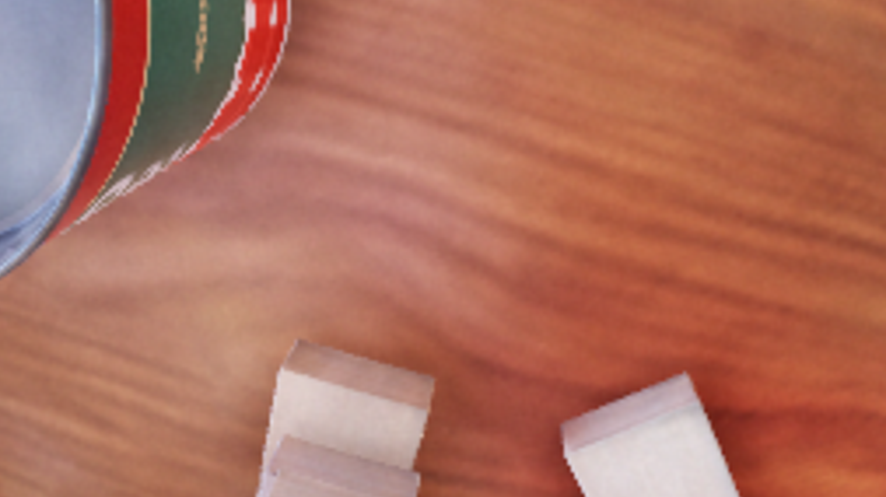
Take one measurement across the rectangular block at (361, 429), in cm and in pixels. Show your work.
Actual size: about 3.0 cm
Endpoints: (273, 412), (419, 441)
Apparent size = sqrt((419 - 273)^2 + (441 - 412)^2) = 149 px
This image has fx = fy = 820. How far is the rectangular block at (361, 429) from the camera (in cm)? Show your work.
Depth = focal length * actual size / apparent size = 820 * 3.0 / 149 = 16.5 cm
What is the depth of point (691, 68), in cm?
15.2
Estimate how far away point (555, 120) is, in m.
0.15
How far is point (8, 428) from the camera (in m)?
0.18
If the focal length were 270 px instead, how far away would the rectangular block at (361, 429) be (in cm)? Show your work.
Depth = focal length * actual size / apparent size = 270 * 3.0 / 149 = 5.4 cm
